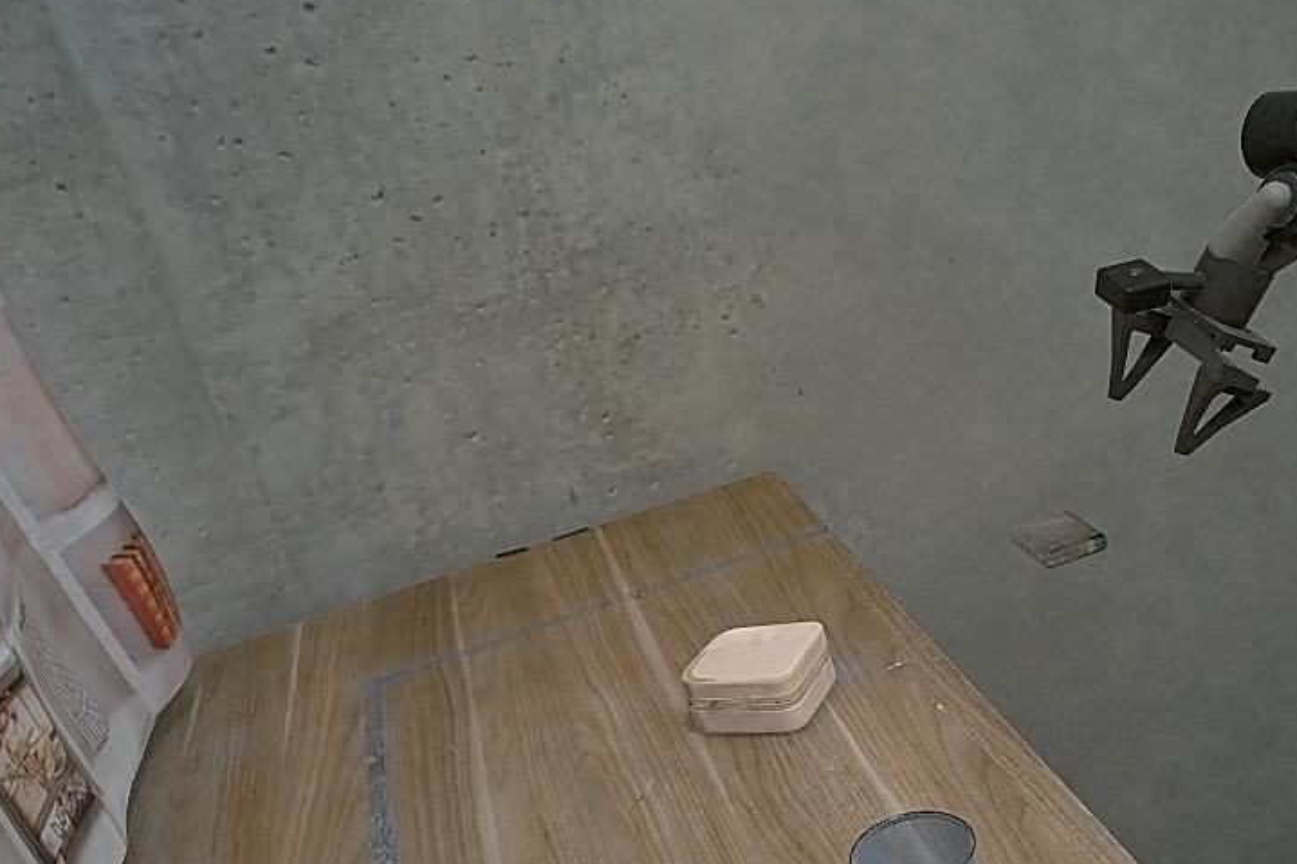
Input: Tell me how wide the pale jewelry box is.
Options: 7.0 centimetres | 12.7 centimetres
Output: 12.7 centimetres
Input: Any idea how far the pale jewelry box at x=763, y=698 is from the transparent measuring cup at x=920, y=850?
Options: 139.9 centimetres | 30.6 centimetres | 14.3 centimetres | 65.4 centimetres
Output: 30.6 centimetres
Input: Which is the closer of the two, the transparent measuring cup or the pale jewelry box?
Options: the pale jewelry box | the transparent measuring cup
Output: the transparent measuring cup
